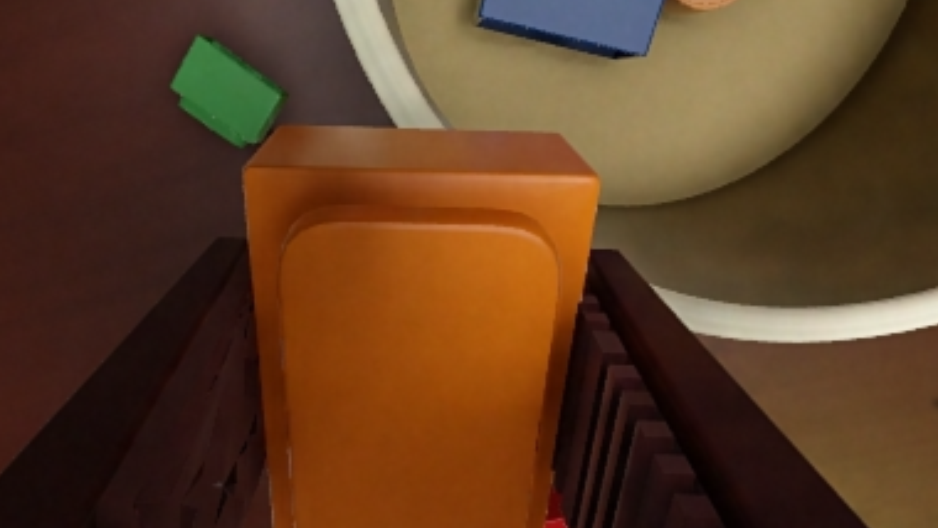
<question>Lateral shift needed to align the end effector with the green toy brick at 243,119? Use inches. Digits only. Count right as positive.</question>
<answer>-2.2</answer>
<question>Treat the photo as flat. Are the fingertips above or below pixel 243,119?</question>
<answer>below</answer>
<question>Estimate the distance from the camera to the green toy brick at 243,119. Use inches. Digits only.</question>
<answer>9.1</answer>
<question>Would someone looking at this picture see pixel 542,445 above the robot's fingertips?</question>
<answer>no</answer>
